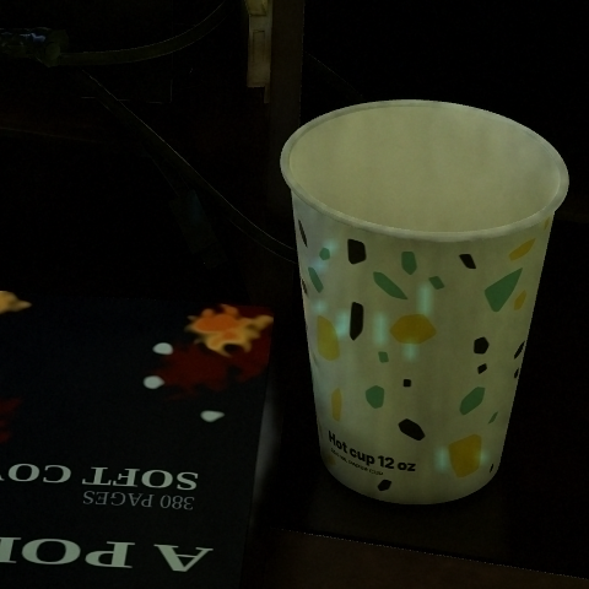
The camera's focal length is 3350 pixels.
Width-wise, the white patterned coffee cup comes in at 3.0 in.
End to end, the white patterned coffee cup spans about 5.1 in.
